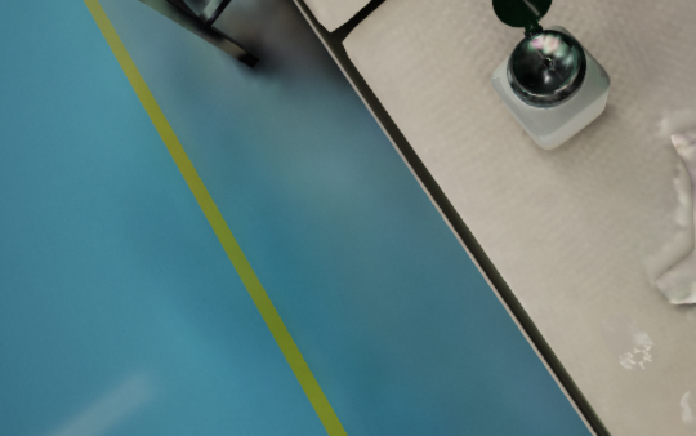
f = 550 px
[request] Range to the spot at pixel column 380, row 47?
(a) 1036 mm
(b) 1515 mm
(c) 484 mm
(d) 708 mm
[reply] c
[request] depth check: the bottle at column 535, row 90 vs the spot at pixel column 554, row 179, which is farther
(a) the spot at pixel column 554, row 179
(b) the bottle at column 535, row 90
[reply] a
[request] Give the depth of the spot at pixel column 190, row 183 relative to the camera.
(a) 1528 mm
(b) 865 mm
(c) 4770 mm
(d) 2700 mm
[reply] a
